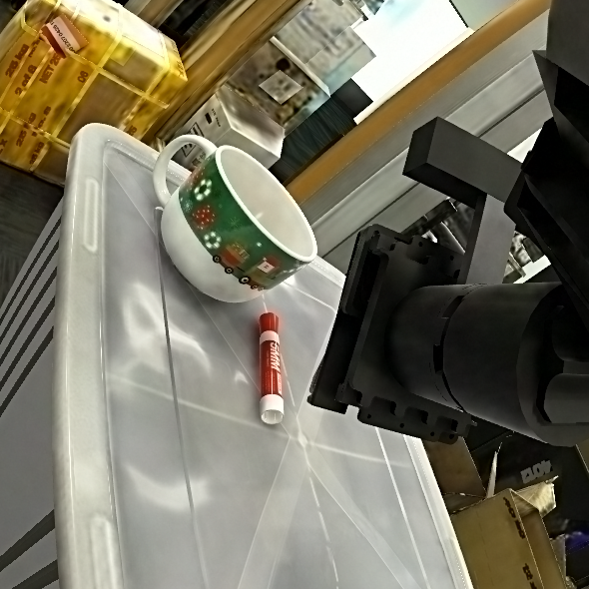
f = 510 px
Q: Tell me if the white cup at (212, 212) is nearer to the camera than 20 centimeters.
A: no
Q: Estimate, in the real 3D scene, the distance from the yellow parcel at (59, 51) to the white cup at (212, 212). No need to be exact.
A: The distance of the yellow parcel at (59, 51) from the white cup at (212, 212) is about 104 centimeters.
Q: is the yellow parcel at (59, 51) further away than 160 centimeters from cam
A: no
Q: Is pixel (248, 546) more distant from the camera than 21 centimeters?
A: yes
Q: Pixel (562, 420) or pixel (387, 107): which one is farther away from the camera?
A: Of pixel (562, 420) and pixel (387, 107), the more distant from the viewpoint is pixel (387, 107).
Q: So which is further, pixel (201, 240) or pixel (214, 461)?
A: Of pixel (201, 240) and pixel (214, 461), the one with the larger depth is pixel (201, 240).
